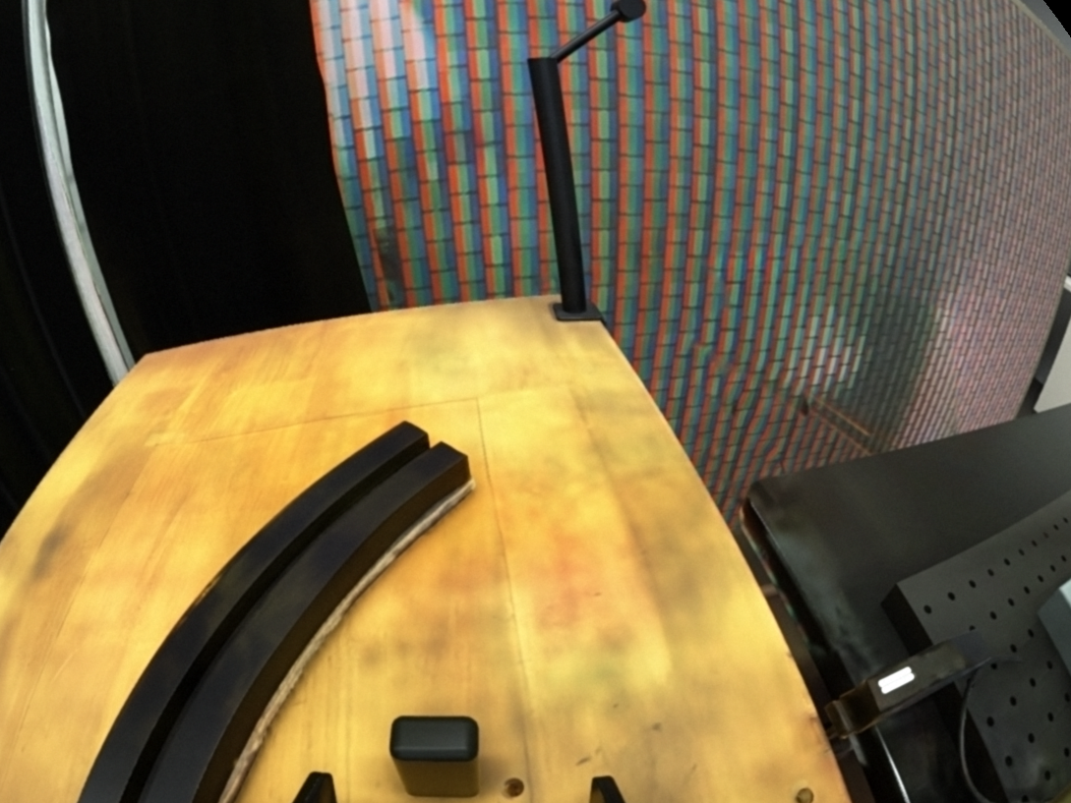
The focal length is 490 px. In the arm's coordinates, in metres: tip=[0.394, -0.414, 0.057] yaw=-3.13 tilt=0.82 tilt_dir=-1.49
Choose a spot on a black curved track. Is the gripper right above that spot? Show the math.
Black curved track: pixel (173, 774)
Where the gripper would land: (472, 801)
Gap right in the picture ≈ -0.125 m
Gap up in the picture ≈ -0.012 m (measured in the arm's xy plane; from this camera angle, the point appears above the landing spot)
Picture right, in the arm's axes = (cos(yaw), sin(yaw)) = (cos(-3.13), sin(-3.13)) = (-1.000, -0.012)
Picture up, in the arm's axes = (-sin(yaw), cos(yaw)) = (0.012, -1.000)
Move = gap right * picture right + gap up * picture up = -0.125 * (-1.000, -0.012) + (-0.012) * (0.012, -1.000) = (0.125, 0.013) m
Goal = tip + move = (0.394, -0.414) + (0.125, 0.013) = (0.519, -0.401) m
Distance to move = sqrt(0.125^2 + 0.013^2) = 0.126 m
Lined up (within 0.02 m)? 0.126 >= 0.02, so no
